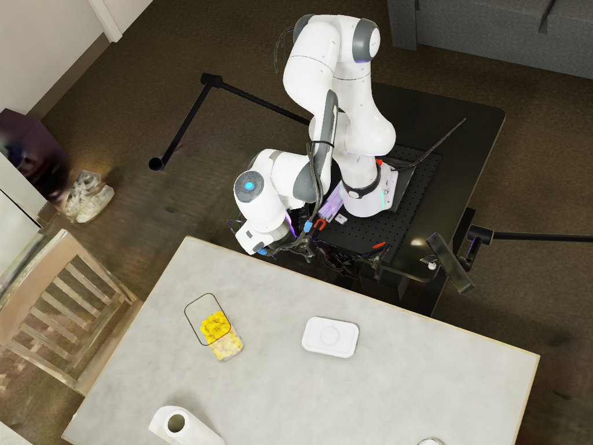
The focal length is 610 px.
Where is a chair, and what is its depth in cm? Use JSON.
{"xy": [45, 268], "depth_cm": 209.3}
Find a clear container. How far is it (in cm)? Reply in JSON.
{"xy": [224, 351], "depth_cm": 181.1}
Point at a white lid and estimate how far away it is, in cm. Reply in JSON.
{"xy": [330, 334], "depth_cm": 179.2}
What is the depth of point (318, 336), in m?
1.811
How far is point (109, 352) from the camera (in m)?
2.321
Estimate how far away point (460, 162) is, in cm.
212.1
